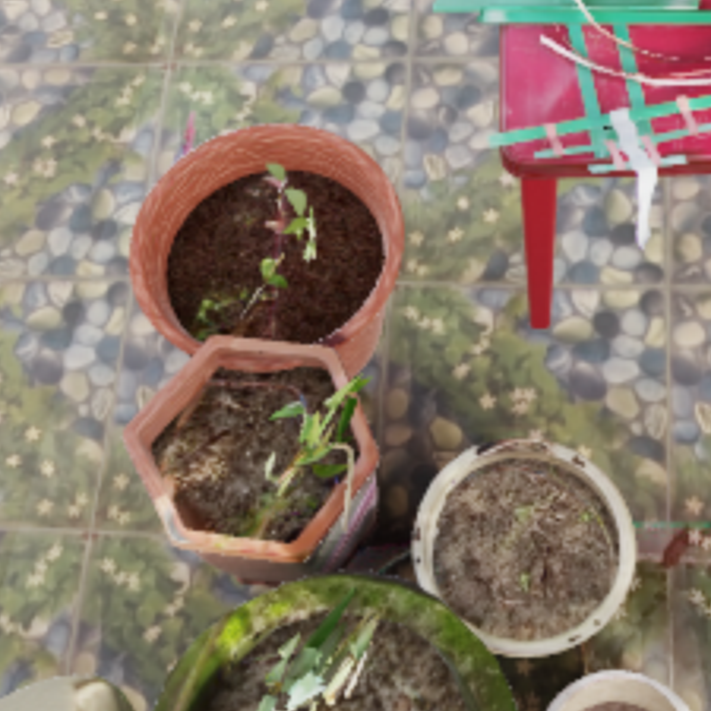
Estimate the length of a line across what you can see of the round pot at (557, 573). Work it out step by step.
Physical span ≈ 27.2 cm
Opposite edges: (444, 467), (609, 617)
Apparent span = sqrt((609 - 444)^2 + (617 - 467)^2) = 223 px
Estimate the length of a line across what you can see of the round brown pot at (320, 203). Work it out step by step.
Physical span ≈ 37.2 cm
Opposite edges: (133, 224), (401, 261)
Apparent span = sqrt((401 - 133)^2 + (261 - 224)^2) = 271 px
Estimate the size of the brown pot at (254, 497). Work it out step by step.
Physical span ≈ 30.0 cm
Opposite edges: (133, 461), (379, 461)
Apparent span = 379 - 133 = 246 px
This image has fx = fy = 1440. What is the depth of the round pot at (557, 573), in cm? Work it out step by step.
Distance from the camera = focal length * physical span / apparent span = 1440 * 27.2 / 223 = 175.6 cm
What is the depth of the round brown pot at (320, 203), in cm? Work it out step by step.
Distance from the camera = focal length * physical span / apparent span = 1440 * 37.2 / 271 = 197.7 cm
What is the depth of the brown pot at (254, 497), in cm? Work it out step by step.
Distance from the camera = focal length * physical span / apparent span = 1440 * 30.0 / 246 = 175.6 cm
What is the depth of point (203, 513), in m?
1.760
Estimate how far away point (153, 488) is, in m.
1.736
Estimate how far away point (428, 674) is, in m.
1.650
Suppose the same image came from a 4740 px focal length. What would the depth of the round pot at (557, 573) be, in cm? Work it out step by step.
Distance from the camera = focal length * physical span / apparent span = 4740 * 27.2 / 223 = 578.2 cm
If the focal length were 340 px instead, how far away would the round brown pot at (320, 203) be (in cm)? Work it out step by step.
Distance from the camera = focal length * physical span / apparent span = 340 * 37.2 / 271 = 46.7 cm
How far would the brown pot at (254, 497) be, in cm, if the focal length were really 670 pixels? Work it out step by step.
Distance from the camera = focal length * physical span / apparent span = 670 * 30.0 / 246 = 81.7 cm
